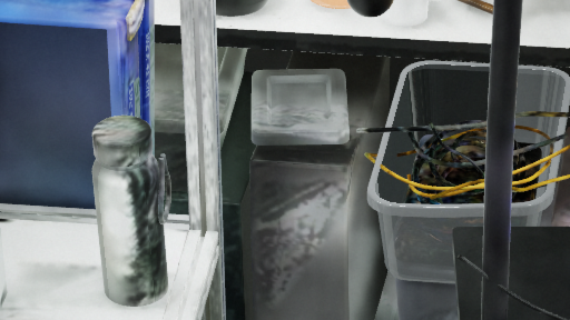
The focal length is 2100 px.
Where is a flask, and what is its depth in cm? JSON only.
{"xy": [137, 207], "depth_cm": 250.1}
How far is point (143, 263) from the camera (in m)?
2.546
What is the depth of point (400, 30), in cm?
290.1
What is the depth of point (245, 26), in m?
2.918
